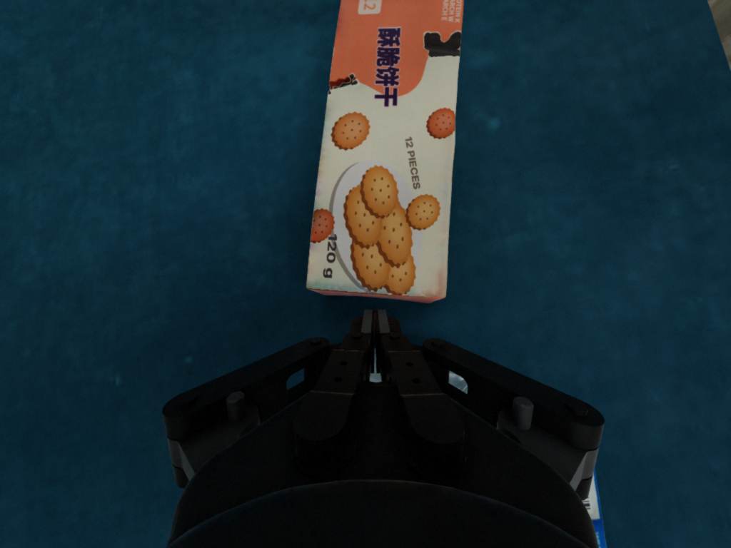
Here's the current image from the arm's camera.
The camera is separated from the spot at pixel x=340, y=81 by 17 cm.
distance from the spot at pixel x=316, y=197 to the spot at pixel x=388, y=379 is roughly 12 cm
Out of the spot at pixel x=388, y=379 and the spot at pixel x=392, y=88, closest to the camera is the spot at pixel x=388, y=379.
